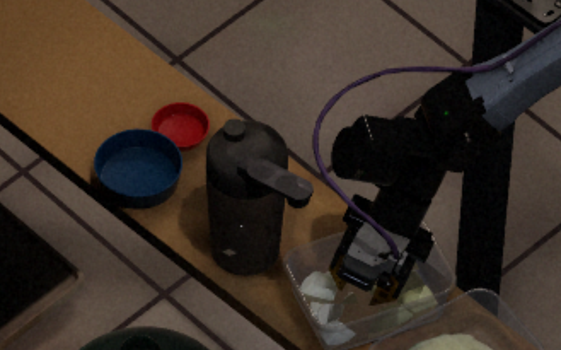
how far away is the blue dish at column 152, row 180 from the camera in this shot Approx. 468 cm
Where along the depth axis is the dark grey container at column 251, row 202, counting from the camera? Approx. 449 cm
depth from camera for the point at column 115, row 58 Approx. 480 cm
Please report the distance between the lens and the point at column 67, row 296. Approx. 592 cm
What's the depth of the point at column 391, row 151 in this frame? Approx. 441 cm
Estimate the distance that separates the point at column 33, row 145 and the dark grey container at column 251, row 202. Approx. 36 cm
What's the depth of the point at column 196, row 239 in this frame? Approx. 463 cm
